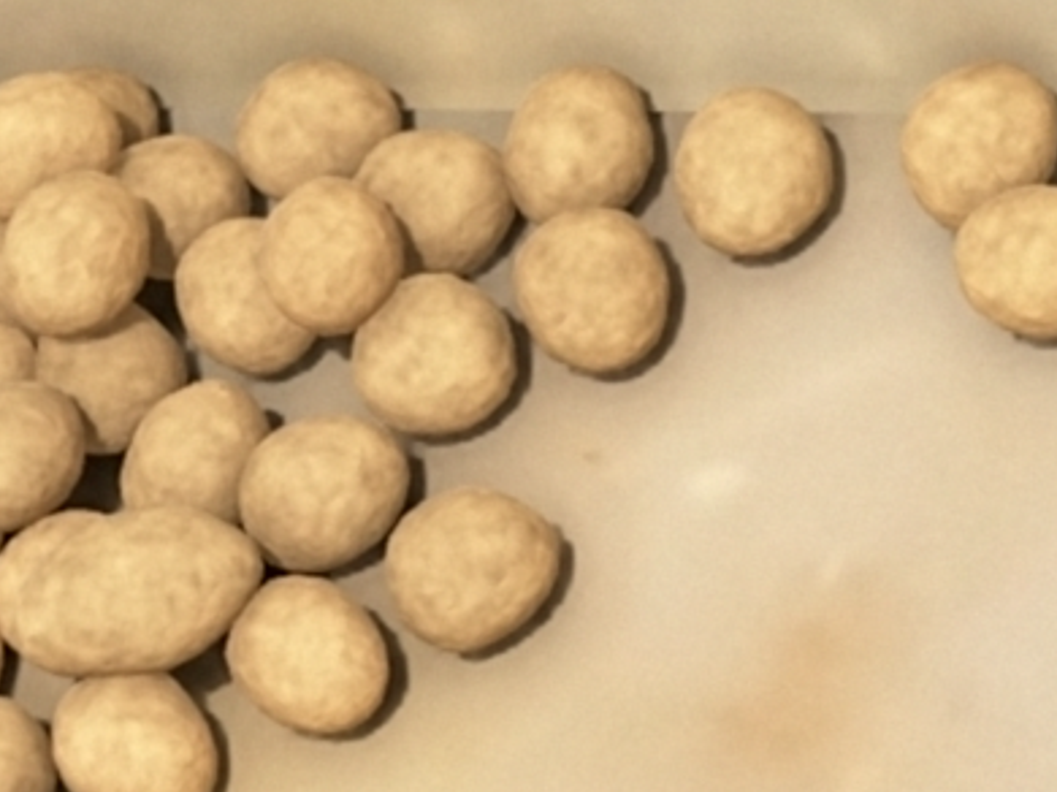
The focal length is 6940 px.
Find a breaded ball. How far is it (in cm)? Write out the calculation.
Position in the image: (752, 172)
Edges: (753, 86), (753, 254)
Span in the image = 254 − 86 = 168 px
True span ≈ 2.9 cm
Depth = focal length × true span / span in the image = 6940 × 2.9 / 168 = 119.8 cm
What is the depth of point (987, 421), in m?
1.189
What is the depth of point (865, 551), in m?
1.185
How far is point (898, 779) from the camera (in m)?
1.159
